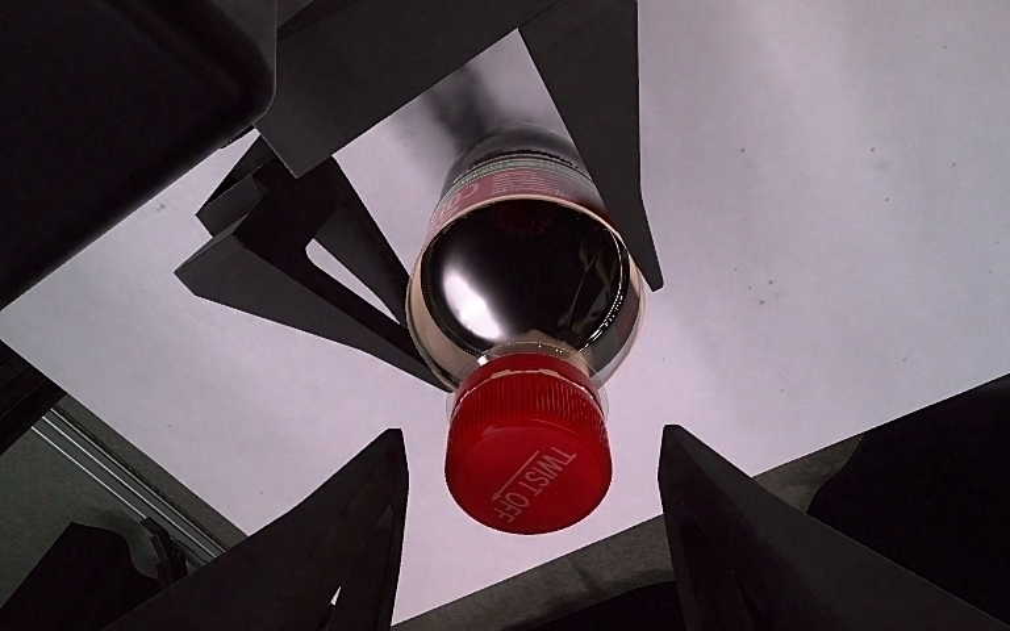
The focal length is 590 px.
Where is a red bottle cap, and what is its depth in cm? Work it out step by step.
Position in the image: (525, 441)
Endpoints: (446, 453), (609, 453)
Size in pixels = 609 - 446 = 163 px
Physical size ~ 2.8 cm
Depth = focal length * physical size / size in pixels = 590 * 2.8 / 163 = 10.1 cm
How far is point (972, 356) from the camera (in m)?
0.280
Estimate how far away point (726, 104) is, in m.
0.225
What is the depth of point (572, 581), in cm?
141.4
